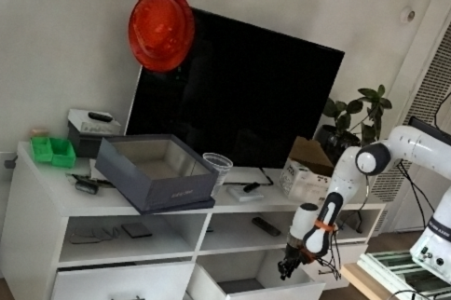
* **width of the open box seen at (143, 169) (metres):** 0.4
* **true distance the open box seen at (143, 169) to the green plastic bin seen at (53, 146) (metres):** 0.3
